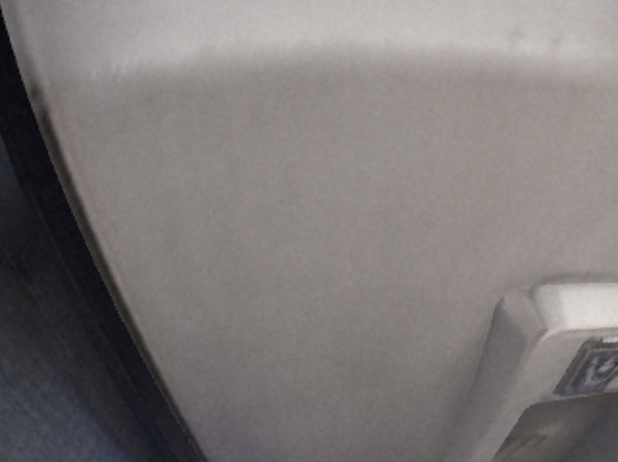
- How far away does the spot at pixel (422, 351) sit from the point where this was shot? Reply in plain English.
- Looking through the camera, the spot at pixel (422, 351) is about 4.6 inches away.
- Give the depth of the spot at pixel (538, 326) relative to the camera. Reply in plain English.
- Measured from the camera, the spot at pixel (538, 326) is 3.7 inches away.
- Estimate the camera's range to the spot at pixel (505, 359). Reply in plain English.
- The distance between the lens and the spot at pixel (505, 359) is 4.1 inches.
- Determine whether the spot at pixel (516, 41) is positioned at a distance of less than 4 inches from the camera. Write 1 for yes and 0 for no.
- 1
- The spot at pixel (399, 218) is how far from the camera? Reply in plain English.
- The z-distance from the camera to the spot at pixel (399, 218) is 3.6 inches.
- What is the depth value of the spot at pixel (230, 401)? Reply in plain English.
- The spot at pixel (230, 401) is at a depth of 5.5 inches.
- Distance from the spot at pixel (399, 218) to the spot at pixel (422, 351)? Reply in plain English.
- The 3D distance between the spot at pixel (422, 351) and the spot at pixel (399, 218) comes to 1.8 inches.
- please estimate depth for the spot at pixel (216, 305)
Reply in plain English.
- The spot at pixel (216, 305) appears at a camera distance of 4.4 inches.
